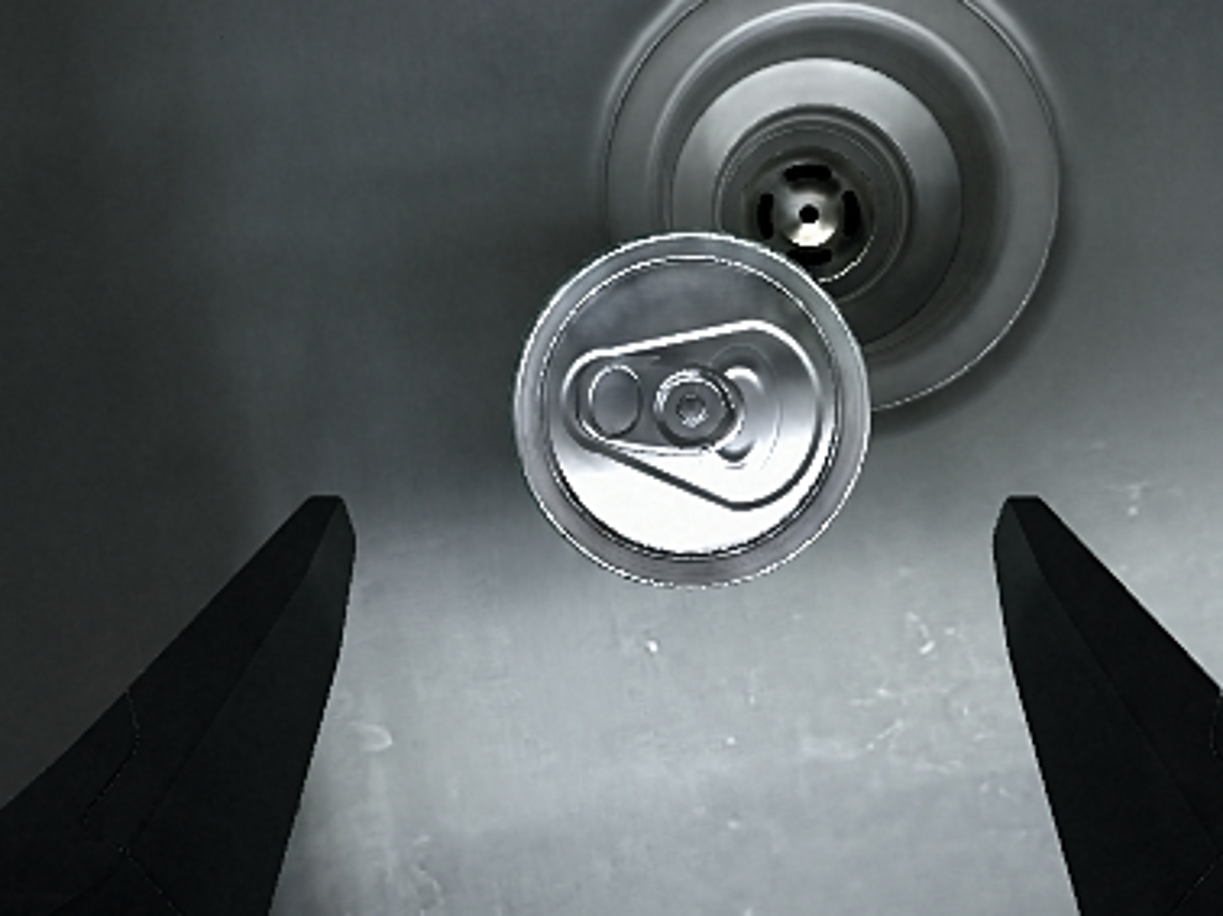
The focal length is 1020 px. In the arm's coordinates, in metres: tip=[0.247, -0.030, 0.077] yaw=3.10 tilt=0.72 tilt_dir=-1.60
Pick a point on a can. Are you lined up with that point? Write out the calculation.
Can: pixel (674, 474)
Spot straight below the gripper: (675, 501)
Error right in the image ≈ 0.000 m
Error up in the image ≈ 0.005 m
Image right, in the arm's axes = (cos(yaw), sin(yaw)) = (cos(3.10), sin(3.10)) = (-0.999, 0.042)
Image up, in the arm's axes = (-sin(yaw), cos(yaw)) = (-0.042, -0.999)
Move = error right × image right + error up × image up = 0.000 × (-0.999, 0.042) + 0.005 × (-0.042, -0.999) = (0.000, -0.005) m
Target = tip + move = (0.247, -0.030) + (0.000, -0.005) = (0.247, -0.035) m
Length of the move = √(0.000² + (-0.005)²) = 0.005 m
Lined up (within 0.02 m)? 0.005 < 0.02, so yes
